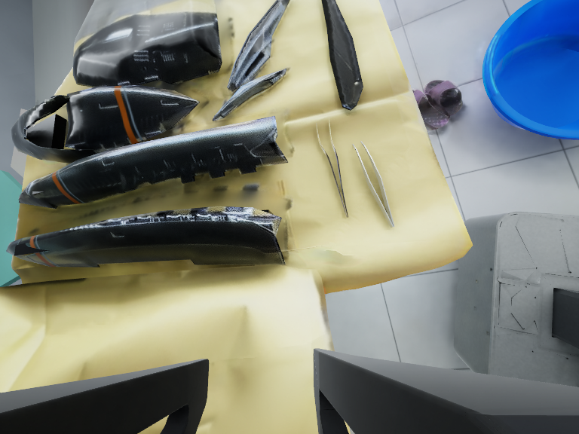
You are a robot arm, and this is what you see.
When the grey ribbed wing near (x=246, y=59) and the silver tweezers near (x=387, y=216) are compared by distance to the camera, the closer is the silver tweezers.
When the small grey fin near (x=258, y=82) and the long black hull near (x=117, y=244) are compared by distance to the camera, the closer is the long black hull.
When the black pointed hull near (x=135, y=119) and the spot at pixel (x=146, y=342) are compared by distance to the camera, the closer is the spot at pixel (x=146, y=342).
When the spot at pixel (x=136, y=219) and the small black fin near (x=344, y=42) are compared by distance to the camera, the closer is the spot at pixel (x=136, y=219).
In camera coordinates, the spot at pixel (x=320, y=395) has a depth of 6 cm.
